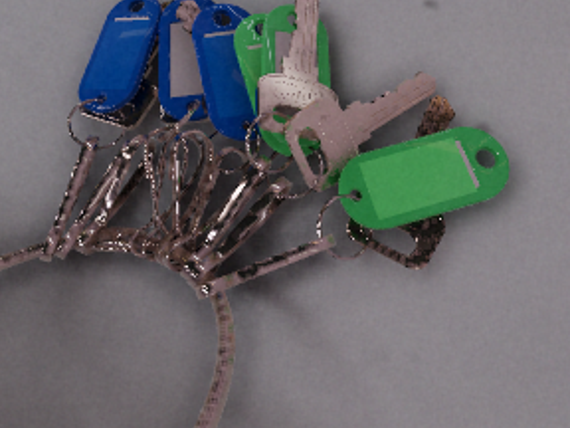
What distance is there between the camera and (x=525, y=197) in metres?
0.126

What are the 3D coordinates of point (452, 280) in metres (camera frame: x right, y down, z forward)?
(0.043, 0.014, 0.124)

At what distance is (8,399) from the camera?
0.129 meters

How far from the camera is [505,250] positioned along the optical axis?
12.4 centimetres

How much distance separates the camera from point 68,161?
0.140m

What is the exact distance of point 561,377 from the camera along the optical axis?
118 millimetres

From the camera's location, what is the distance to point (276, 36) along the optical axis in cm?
12.8

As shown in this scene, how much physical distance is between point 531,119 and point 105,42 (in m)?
0.139

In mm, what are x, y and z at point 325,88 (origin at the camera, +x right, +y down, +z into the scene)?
(12, -39, 127)

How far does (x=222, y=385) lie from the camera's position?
90mm

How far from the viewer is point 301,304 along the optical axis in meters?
0.126

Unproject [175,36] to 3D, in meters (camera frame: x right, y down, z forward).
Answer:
(-0.038, -0.062, 0.139)

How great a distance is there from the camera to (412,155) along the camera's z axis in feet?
0.407
